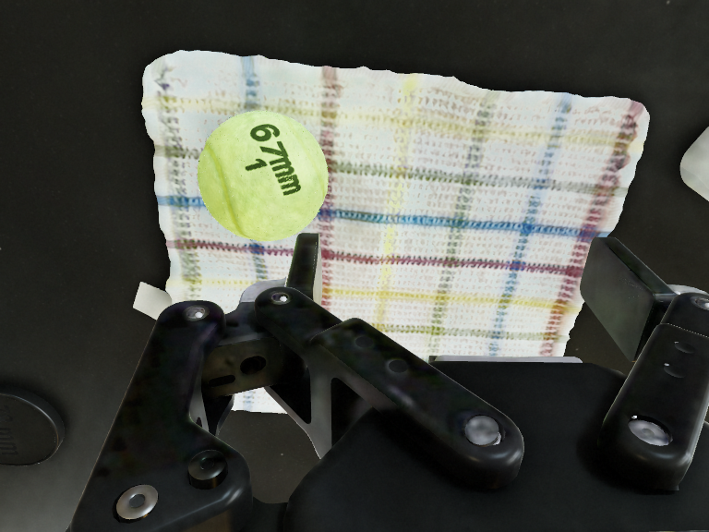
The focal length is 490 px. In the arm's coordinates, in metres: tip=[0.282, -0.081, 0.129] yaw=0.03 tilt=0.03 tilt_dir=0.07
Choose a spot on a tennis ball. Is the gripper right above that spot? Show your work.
Tennis ball: at (263, 195)
Spot straight below the gripper: (402, 151)
Offset right in the image ≈ -0.071 m
Offset up in the image ≈ -0.004 m
Image right, in the arm's axes = (cos(yaw), sin(yaw)) = (cos(0.03), sin(0.03)) = (1.000, 0.030)
Image up, in the arm's axes = (-sin(yaw), cos(yaw)) = (-0.030, 1.000)
Move = offset right · image right + offset up · image up = -0.071 · (1.000, 0.030) + (-0.004) · (-0.030, 1.000) = (-0.071, -0.006) m
Target = tip + move = (0.282, -0.081) + (-0.071, -0.006) = (0.211, -0.087) m
Length of the move = √((-0.071)² + (-0.006)²) = 0.071 m
Lined up (within 0.02 m)? 0.071 ≥ 0.02, so no
